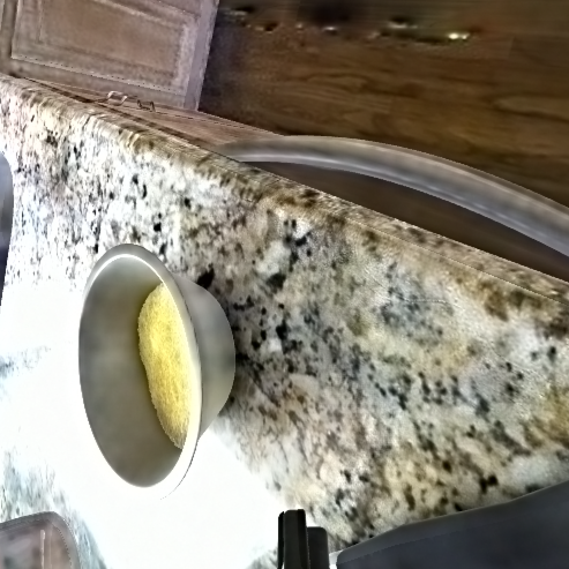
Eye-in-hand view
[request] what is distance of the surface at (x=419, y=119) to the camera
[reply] 44.0 inches
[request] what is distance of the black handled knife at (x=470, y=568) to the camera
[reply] 7.4 inches
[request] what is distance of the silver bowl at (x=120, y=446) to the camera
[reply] 12.2 inches
